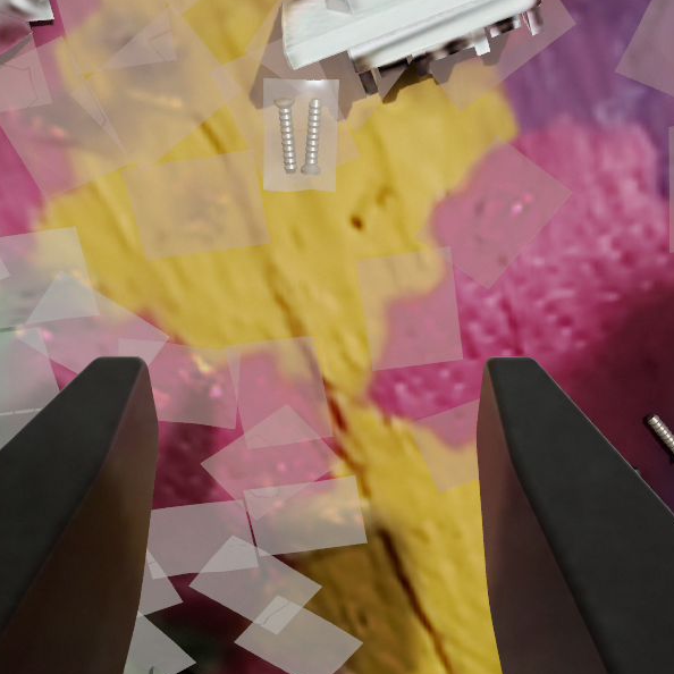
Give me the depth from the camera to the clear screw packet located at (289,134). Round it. 19 cm
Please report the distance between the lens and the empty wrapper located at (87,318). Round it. 21 cm
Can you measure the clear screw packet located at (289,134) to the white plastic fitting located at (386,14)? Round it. 4 cm
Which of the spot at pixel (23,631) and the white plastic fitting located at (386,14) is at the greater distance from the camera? the white plastic fitting located at (386,14)
